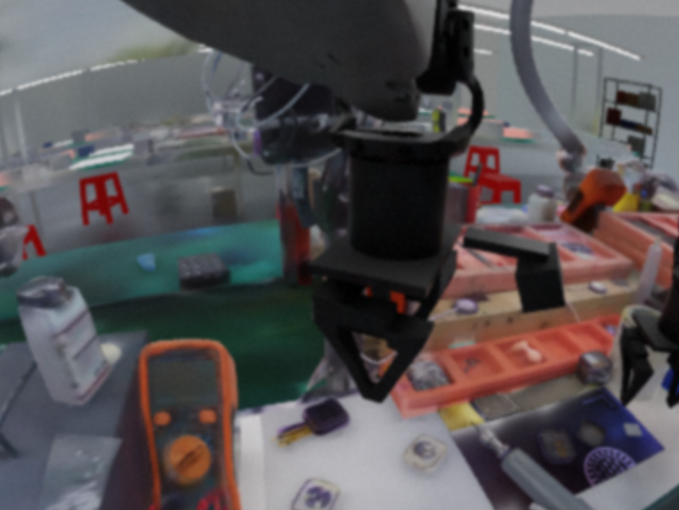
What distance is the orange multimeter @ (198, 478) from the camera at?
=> Roughly 31.7 cm
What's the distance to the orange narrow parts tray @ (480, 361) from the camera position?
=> Roughly 55.6 cm
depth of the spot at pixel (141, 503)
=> Roughly 28.4 cm
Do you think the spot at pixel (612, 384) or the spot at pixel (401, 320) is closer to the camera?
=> The spot at pixel (401, 320)
